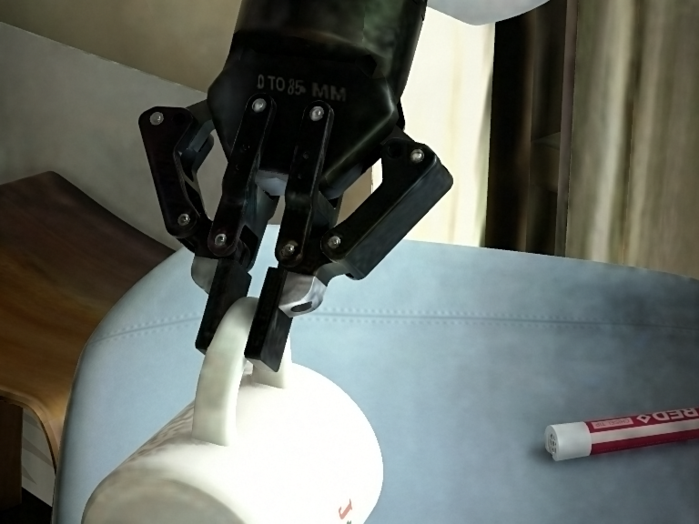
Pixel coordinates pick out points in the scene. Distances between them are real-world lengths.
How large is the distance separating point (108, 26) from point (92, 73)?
0.05m

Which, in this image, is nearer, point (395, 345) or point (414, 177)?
point (414, 177)

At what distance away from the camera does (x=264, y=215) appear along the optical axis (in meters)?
0.90

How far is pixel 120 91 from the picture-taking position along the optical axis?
6.457 ft

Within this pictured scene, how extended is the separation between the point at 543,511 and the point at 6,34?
118.7 centimetres

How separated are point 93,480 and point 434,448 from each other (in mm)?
169

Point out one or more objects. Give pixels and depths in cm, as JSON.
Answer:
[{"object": "marker", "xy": [629, 428], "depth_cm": 108.7}]

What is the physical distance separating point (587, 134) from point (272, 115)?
1014 millimetres

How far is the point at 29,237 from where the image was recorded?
1941mm

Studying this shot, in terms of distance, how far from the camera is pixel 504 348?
46.32 inches

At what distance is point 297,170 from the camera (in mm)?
875

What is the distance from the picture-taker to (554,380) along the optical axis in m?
1.16

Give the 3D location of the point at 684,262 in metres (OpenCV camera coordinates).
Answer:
(0.296, 0.000, 1.934)

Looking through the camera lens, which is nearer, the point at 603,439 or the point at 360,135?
the point at 360,135

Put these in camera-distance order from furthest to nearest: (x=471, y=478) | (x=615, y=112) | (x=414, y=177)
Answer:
(x=615, y=112) > (x=471, y=478) > (x=414, y=177)

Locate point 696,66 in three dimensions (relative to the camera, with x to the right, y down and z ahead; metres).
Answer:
(0.295, -0.166, 1.862)

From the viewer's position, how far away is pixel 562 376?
116.0 cm

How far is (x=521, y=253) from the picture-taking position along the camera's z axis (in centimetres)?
123.5
